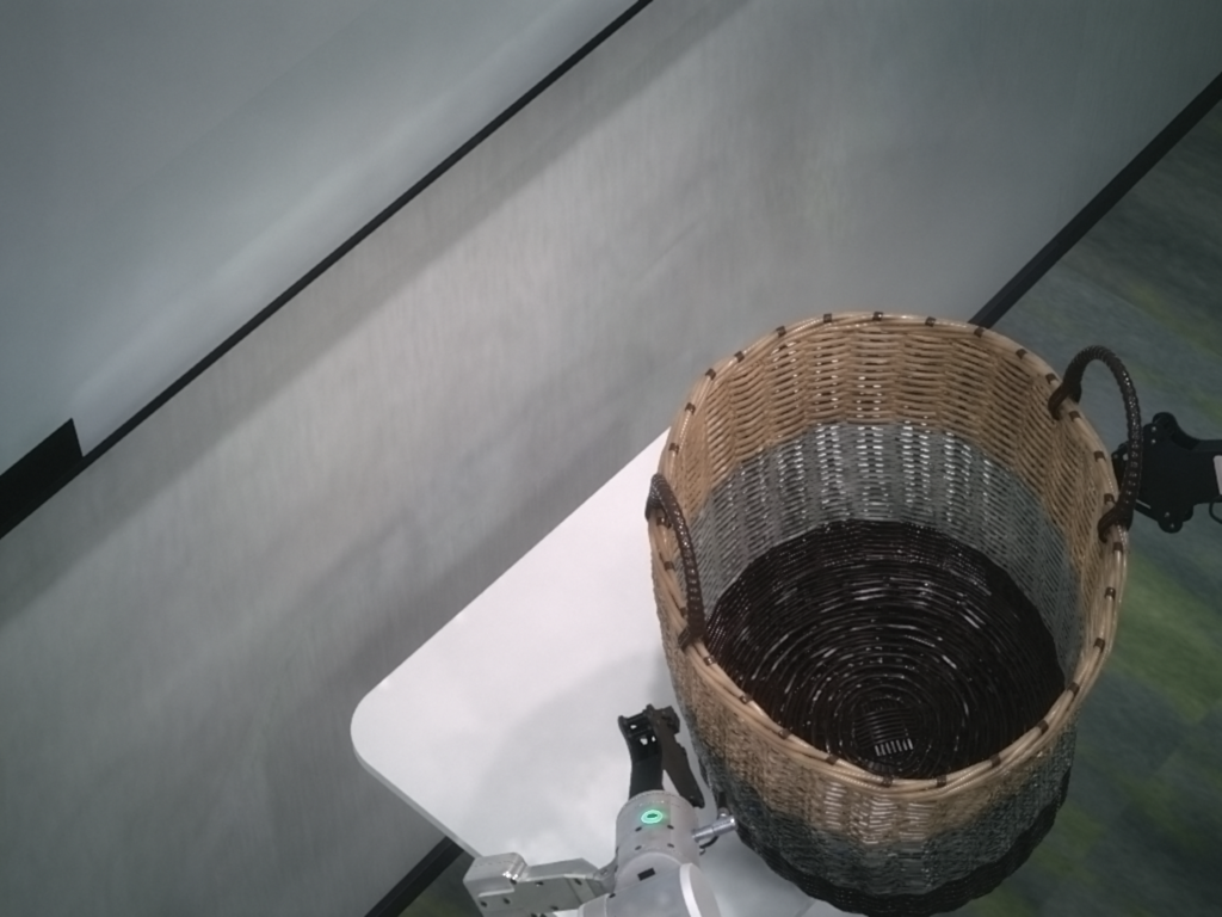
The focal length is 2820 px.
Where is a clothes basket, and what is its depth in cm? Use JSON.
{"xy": [905, 564], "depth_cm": 237.1}
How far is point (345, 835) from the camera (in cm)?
267.9
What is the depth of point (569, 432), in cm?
260.8
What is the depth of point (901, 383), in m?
2.237
